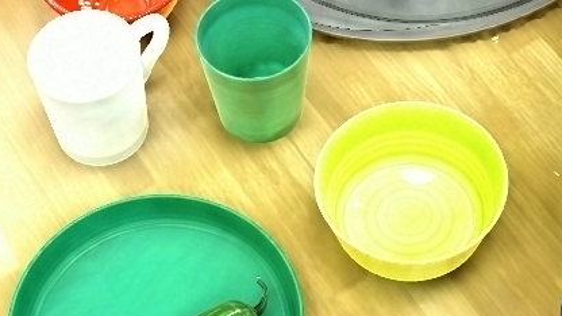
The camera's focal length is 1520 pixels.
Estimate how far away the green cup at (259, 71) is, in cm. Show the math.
Real size ≈ 6.7 cm
Edges: (204, 71), (307, 71)
Apparent size = 307 - 204 = 103 px
Depth = focal length × real size / apparent size = 1520 × 6.7 / 103 = 98.9 cm
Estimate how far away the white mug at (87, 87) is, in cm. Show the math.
Real size ≈ 10.1 cm
Edges: (72, 157), (105, 12)
Apparent size = √((105 - 72)² + (157 - 12)²) = 149 px
Depth = focal length × real size / apparent size = 1520 × 10.1 / 149 = 103.0 cm
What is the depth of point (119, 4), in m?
1.095
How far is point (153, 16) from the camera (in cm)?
99.6
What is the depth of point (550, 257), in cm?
96.4
